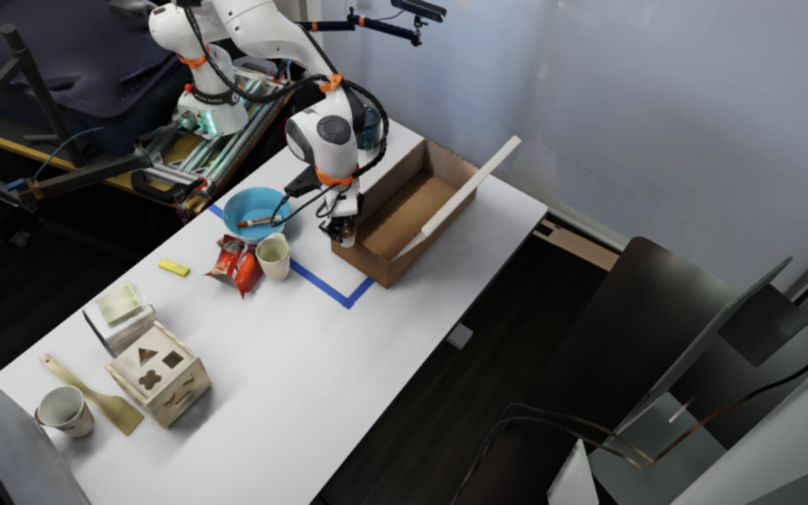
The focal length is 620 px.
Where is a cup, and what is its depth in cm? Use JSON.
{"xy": [65, 415], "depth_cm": 136.3}
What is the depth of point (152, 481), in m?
1.311
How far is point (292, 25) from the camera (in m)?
1.262
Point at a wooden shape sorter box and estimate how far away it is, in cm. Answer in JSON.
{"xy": [170, 403], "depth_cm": 133.8}
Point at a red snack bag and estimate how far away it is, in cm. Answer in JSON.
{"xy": [245, 270], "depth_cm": 155.8}
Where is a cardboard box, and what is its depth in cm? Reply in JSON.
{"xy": [409, 211], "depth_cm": 177.6}
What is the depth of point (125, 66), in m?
1.774
